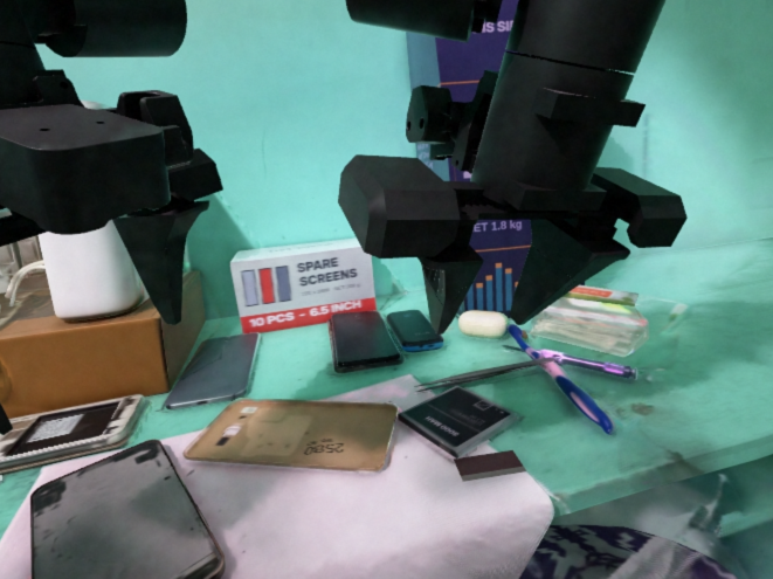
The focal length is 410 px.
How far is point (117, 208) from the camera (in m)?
0.155
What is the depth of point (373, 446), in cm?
30.3
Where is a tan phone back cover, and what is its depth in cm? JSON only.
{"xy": [317, 434], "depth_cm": 32.2}
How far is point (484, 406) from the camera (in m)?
0.337
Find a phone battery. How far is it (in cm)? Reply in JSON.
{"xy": [453, 418], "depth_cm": 32.1}
